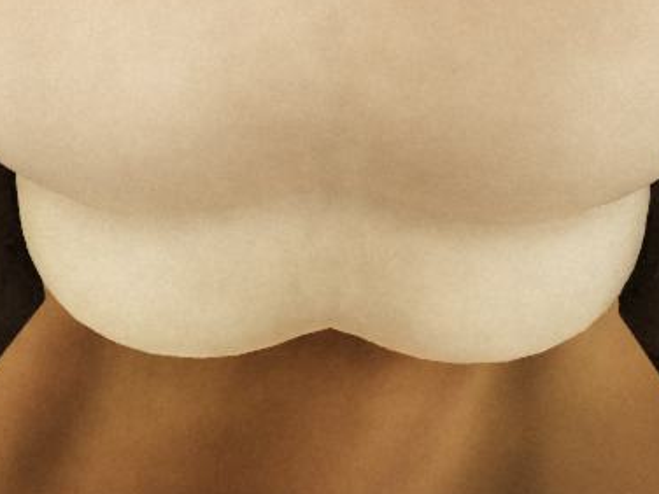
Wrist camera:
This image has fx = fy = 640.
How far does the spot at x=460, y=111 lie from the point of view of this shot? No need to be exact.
The depth is 5 centimeters.
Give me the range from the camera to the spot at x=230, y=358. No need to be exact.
I'd say 14 centimeters.
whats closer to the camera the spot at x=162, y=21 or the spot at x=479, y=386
I'd say the spot at x=162, y=21.
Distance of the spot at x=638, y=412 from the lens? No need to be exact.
Somewhere near 13 centimeters.
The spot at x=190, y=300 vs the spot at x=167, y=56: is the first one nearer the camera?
No.
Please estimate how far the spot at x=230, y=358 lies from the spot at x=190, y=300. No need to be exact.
~7 centimeters
